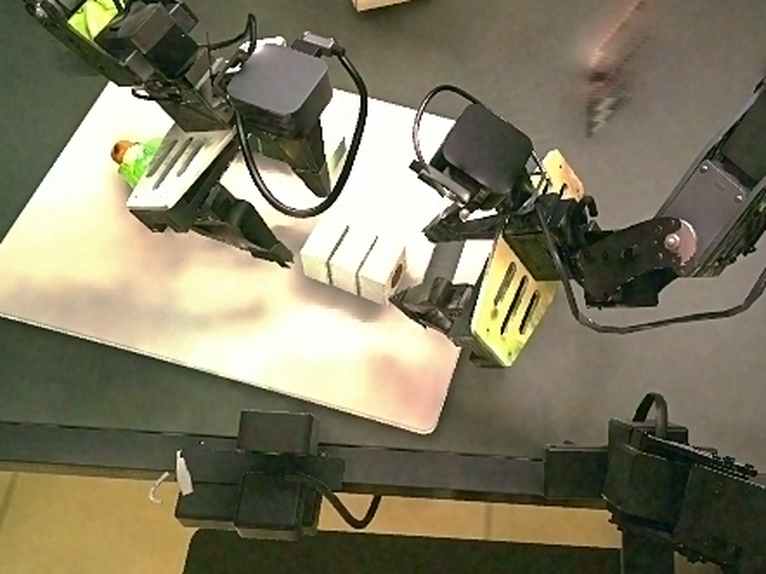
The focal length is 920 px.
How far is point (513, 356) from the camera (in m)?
0.571
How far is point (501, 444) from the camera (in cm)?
65.3
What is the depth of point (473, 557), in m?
1.344
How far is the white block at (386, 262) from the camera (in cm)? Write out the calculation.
Physical size ≈ 4.9 cm
Edges: (368, 299), (396, 243)
Size in the image = √((396 − 368)² + (299 − 243)²) = 63 px
Distance = focal length × physical size / size in the image = 920 × 4.9 / 63 = 71.6 cm
